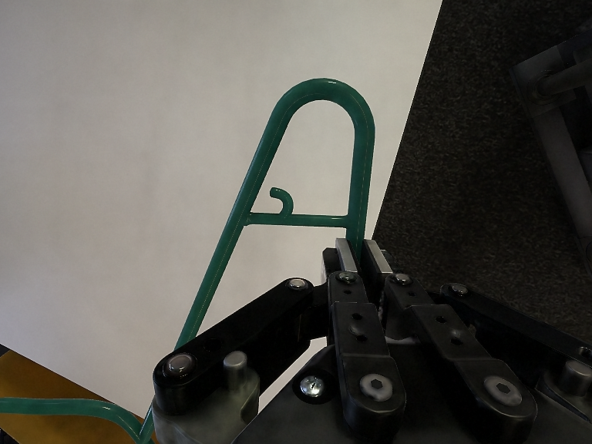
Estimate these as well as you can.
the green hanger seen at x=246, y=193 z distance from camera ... 152 millimetres
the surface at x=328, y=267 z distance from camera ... 141 millimetres
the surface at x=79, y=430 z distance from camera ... 731 millimetres
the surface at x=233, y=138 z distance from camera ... 399 millimetres
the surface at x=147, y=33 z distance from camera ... 404 millimetres
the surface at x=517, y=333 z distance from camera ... 98 millimetres
